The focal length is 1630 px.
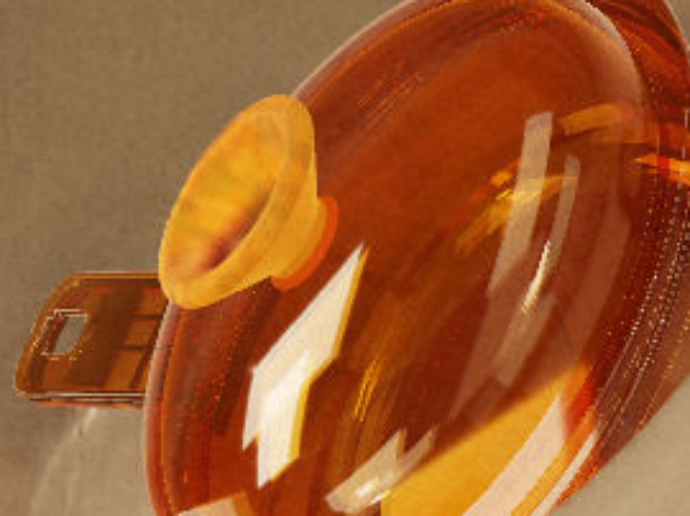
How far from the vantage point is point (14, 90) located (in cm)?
26.6

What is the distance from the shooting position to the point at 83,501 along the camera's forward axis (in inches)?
11.24

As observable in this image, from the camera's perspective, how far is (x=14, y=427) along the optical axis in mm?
312

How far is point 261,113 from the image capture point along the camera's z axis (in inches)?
6.80

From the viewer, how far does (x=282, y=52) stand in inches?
10.08

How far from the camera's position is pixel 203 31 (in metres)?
0.254

